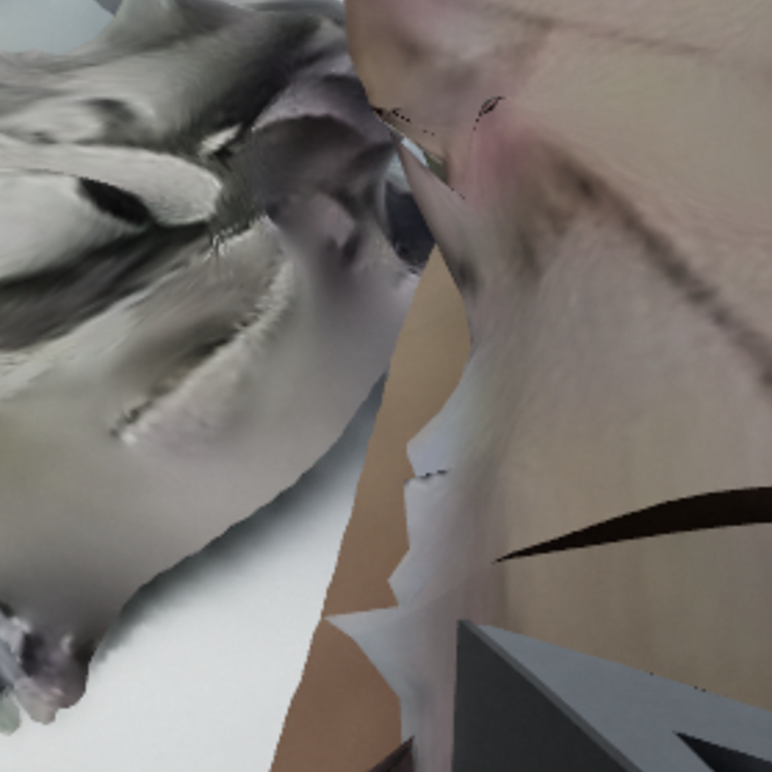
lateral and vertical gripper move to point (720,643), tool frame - 5 cm right and 1 cm down.
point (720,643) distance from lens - 10 cm.
